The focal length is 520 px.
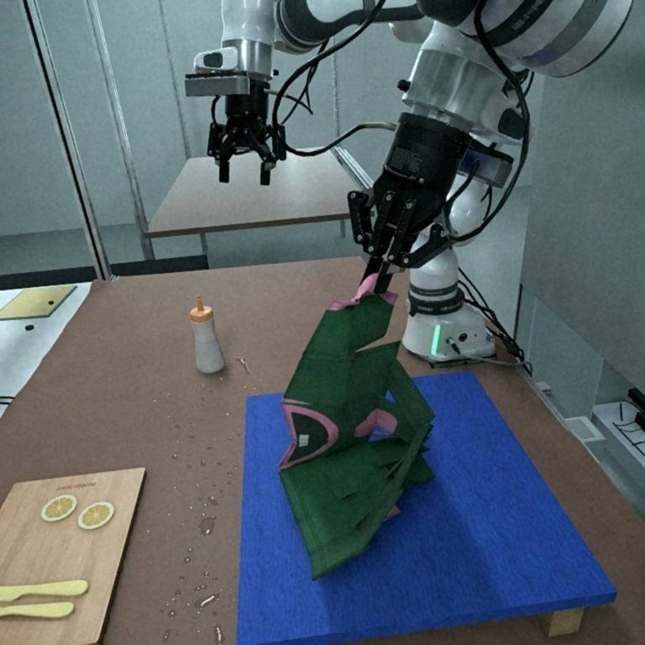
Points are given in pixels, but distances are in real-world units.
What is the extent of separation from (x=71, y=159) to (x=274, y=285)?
2.469 feet

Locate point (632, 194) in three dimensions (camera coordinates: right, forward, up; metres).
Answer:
(0.991, 1.663, 0.409)

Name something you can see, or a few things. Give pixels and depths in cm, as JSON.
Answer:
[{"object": "yellow knife", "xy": [66, 588], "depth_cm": 75.8}, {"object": "yellow fork", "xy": [34, 610], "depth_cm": 72.8}, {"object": "wooden cutting board", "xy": [51, 543], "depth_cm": 83.9}, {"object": "sauce bottle", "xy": [204, 336], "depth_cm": 124.0}]

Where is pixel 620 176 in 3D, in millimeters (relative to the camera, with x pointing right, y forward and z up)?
(980, 1715, 480)

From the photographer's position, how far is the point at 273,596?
63.5 cm

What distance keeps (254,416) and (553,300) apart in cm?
171.6

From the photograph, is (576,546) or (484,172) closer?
(484,172)

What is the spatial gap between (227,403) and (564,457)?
27.39 inches

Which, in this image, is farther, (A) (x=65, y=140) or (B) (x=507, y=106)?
(A) (x=65, y=140)

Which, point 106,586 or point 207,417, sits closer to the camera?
point 106,586

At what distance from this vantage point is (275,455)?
33.62 inches

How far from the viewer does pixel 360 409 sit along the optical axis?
69.4cm

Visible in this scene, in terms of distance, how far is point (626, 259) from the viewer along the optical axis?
1.730 meters

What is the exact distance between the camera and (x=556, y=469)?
3.053 ft

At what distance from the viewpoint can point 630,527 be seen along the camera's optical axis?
81.5cm

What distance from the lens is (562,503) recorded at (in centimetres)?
86.4

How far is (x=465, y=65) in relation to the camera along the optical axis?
1.529 ft

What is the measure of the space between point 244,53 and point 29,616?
89.8cm
